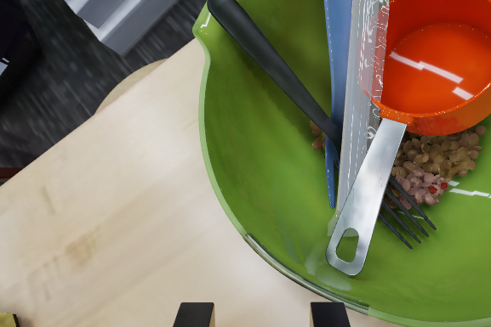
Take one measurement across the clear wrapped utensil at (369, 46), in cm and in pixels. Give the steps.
True size ≈ 1.8 cm
Edges: (348, 45), (385, 48)
Size in pixels = sqrt((385 - 348)^2 + (48 - 45)^2) = 37 px
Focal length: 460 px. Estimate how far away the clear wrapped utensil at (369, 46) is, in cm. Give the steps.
Distance from the camera = focal length * true size / size in pixels = 460 * 1.8 / 37 = 22.4 cm
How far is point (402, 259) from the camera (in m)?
0.233
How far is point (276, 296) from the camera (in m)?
0.276
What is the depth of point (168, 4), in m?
1.526
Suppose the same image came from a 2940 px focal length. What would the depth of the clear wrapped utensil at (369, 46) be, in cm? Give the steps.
Distance from the camera = focal length * true size / size in pixels = 2940 * 1.8 / 37 = 143.0 cm
